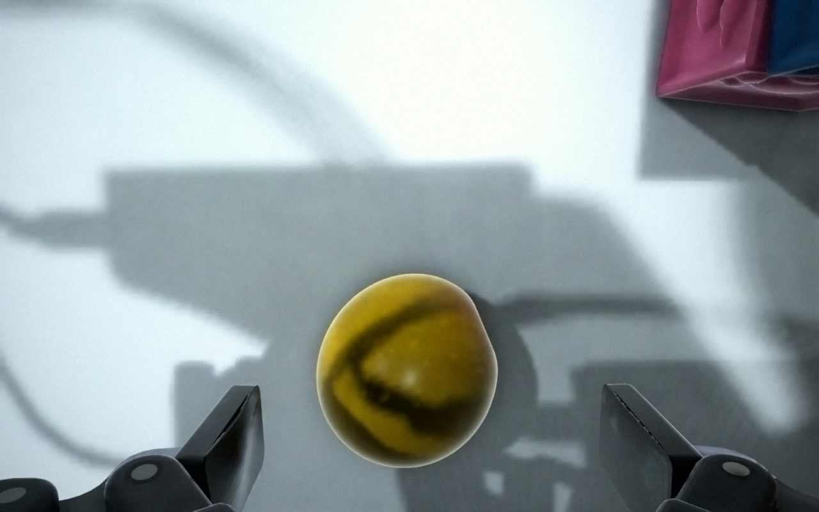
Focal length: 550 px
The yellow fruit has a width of 5.5 centimetres.
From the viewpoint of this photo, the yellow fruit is 15.2 centimetres away.
